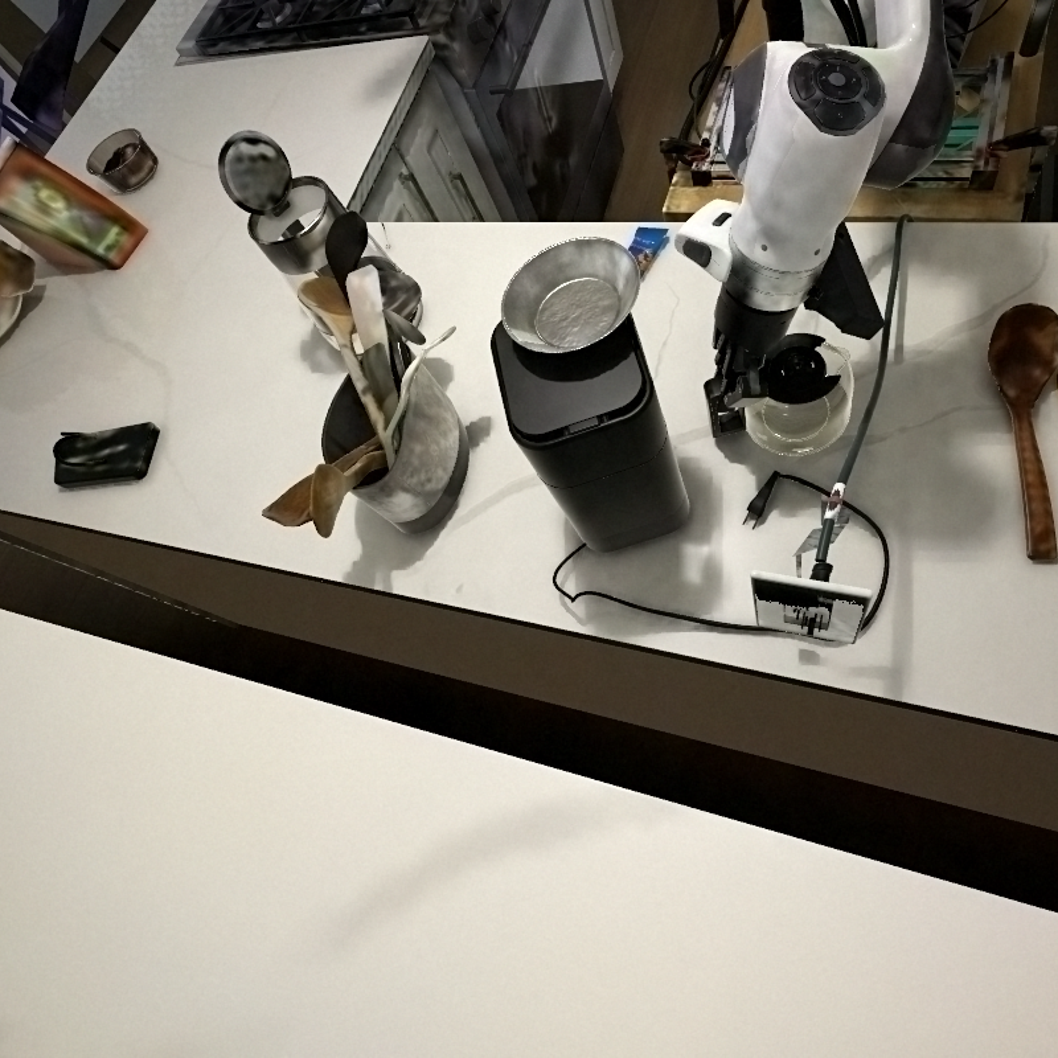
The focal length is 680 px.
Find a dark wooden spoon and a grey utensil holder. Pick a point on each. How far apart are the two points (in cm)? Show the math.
Dark wooden spoon: pixel (1021, 341), depth ~ 77.3 cm
Grey utensil holder: pixel (435, 421), depth ~ 87.4 cm
Gap across the image ~ 68.9 cm
Depth gap = 87.4 - 77.3 = 10.1 cm
Straight-line distance = sqrt(gap across the image**2 + depth gap**2) = sqrt(68.9**2 + 10.1**2) = 69.6 cm
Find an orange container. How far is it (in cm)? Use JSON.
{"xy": [50, 228], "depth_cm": 126.4}
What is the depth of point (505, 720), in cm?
172.9
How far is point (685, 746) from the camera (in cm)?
159.5
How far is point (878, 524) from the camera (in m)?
0.761
